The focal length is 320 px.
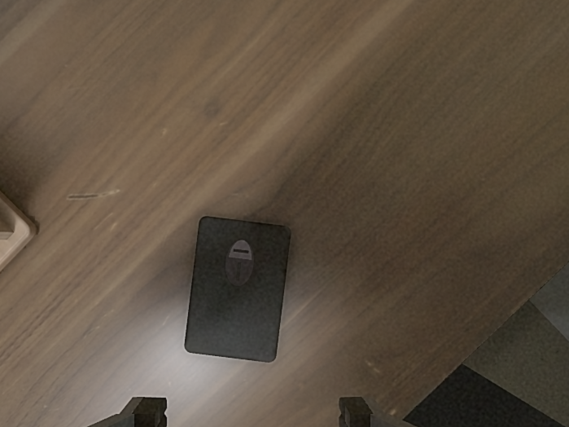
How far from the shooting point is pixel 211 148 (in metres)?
0.236

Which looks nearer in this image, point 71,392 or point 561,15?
point 71,392

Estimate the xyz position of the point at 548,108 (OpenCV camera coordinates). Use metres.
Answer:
(0.188, -0.073, 0.259)

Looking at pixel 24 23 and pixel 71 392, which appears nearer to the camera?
pixel 71 392

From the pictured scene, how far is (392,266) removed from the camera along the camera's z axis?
240mm

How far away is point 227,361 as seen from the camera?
0.736ft

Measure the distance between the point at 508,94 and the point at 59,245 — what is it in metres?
0.344

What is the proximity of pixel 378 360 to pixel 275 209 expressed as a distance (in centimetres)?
13.3

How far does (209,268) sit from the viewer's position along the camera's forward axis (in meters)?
0.224

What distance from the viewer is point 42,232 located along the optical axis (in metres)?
0.221

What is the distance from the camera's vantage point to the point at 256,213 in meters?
0.235

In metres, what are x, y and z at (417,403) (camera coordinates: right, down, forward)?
(0.095, 0.140, 0.234)

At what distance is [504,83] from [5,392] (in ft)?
1.402

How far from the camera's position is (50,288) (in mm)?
218

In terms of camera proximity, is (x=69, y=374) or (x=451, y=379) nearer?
(x=69, y=374)

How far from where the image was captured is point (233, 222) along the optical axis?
0.229 meters

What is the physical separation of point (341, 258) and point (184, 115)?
0.508 ft
